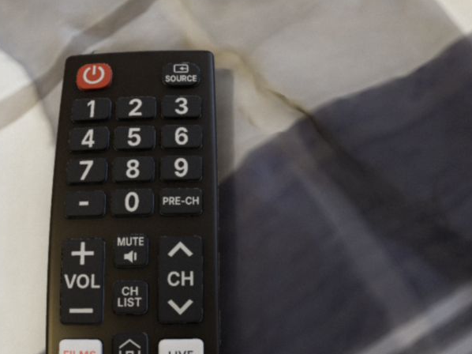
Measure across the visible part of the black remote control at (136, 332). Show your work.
True size ≈ 4.1 cm
Edges: (45, 334), (220, 331)
Size in pixels = √((220 - 45)² + (334 - 331)²) = 175 px
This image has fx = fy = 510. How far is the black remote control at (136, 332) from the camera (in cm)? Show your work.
Depth = focal length × true size / size in pixels = 510 × 4.1 / 175 = 11.9 cm
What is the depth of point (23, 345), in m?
0.142
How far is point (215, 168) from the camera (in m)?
0.127
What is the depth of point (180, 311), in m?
0.116
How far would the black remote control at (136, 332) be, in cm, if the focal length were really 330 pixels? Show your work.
Depth = focal length × true size / size in pixels = 330 × 4.1 / 175 = 7.7 cm
